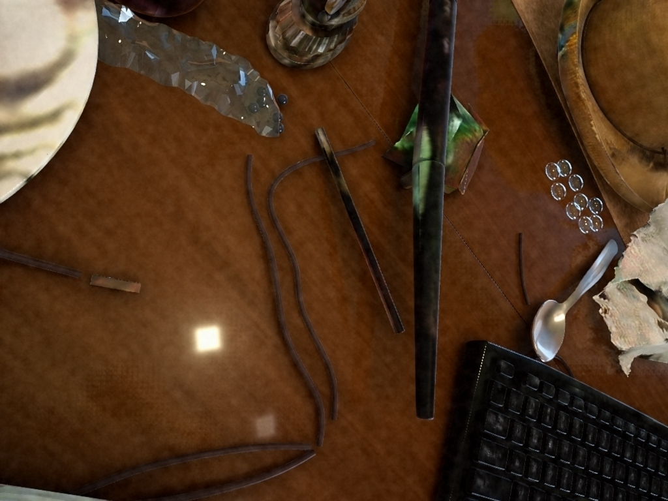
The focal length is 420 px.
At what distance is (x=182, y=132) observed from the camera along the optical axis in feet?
0.76

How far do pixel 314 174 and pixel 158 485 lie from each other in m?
0.19

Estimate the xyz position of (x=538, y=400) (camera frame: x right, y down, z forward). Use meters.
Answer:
(0.151, 0.111, 0.311)

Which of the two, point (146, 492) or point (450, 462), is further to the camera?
point (450, 462)

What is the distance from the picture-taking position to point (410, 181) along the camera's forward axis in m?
0.30

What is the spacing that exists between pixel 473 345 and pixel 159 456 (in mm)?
210

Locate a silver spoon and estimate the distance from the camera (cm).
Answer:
(553, 316), 36.6 cm

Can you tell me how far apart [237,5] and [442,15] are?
155mm

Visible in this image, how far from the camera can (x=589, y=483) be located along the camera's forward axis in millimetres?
325

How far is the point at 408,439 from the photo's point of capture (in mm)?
270

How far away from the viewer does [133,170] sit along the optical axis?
0.705ft

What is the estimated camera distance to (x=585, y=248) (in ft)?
1.39

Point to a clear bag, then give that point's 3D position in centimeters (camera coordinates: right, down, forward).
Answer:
[172, 60], at (-8.6, -10.1, 22.4)

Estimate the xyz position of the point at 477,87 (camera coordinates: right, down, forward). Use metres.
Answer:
(0.130, -0.148, 0.381)

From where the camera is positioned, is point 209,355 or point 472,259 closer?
point 209,355

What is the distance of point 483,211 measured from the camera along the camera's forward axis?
35.2 cm

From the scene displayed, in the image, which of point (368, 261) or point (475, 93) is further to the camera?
point (475, 93)

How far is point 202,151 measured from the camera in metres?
0.24

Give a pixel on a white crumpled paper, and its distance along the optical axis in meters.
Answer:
(625, 317), 0.401 meters

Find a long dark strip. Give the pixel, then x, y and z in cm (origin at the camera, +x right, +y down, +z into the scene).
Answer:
[437, 85], at (7.3, -11.6, 29.7)

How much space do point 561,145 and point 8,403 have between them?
0.49m
